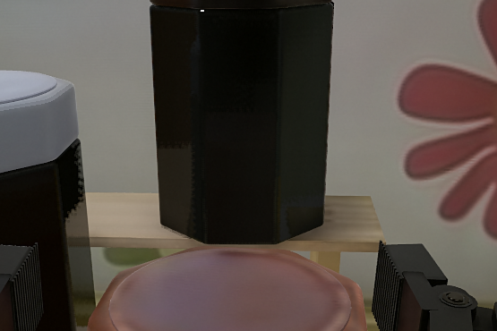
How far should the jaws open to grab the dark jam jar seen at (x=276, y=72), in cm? 6.9 centimetres
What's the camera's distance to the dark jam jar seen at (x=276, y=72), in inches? 9.7 inches
